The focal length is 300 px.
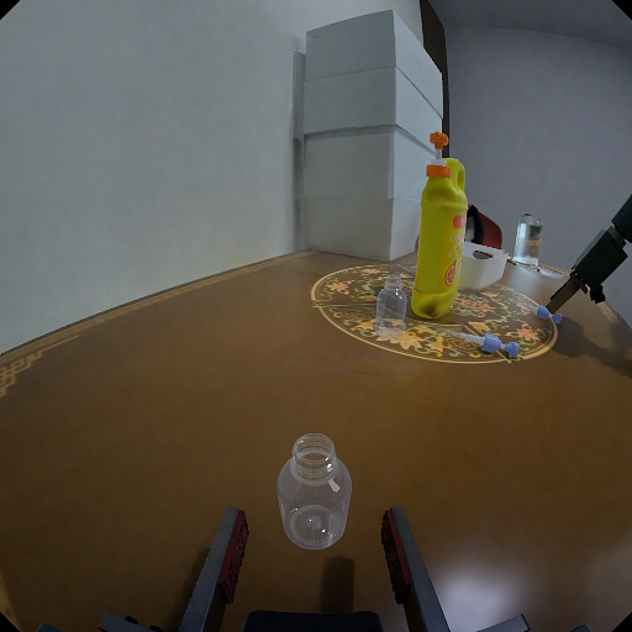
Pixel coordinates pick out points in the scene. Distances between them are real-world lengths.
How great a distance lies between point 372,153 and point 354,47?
31.7 centimetres

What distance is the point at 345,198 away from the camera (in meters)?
0.734

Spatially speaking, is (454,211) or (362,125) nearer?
(454,211)

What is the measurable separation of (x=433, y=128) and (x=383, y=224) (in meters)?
0.483

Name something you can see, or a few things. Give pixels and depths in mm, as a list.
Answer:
- yellow jug [451,232]: 348 mm
- white basket [473,279]: 496 mm
- clear small bottle [310,505]: 106 mm
- white carton [393,95]: 551 mm
- clear glass jar [526,226]: 716 mm

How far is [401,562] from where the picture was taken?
76 millimetres

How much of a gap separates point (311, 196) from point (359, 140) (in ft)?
0.708

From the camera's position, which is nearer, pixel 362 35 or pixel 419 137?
pixel 362 35

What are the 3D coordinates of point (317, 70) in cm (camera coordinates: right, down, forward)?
(0.5, -67.7, 63.0)

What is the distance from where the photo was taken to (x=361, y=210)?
71.9cm

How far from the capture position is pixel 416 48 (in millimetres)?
588

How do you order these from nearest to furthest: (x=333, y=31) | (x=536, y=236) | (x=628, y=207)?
(x=628, y=207)
(x=333, y=31)
(x=536, y=236)

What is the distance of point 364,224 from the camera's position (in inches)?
28.62

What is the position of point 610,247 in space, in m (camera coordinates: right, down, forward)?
(0.375, -0.087, 0.240)

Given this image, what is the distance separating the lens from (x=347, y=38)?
544 mm

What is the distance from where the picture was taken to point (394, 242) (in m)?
0.717

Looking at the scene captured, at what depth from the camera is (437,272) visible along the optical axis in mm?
368
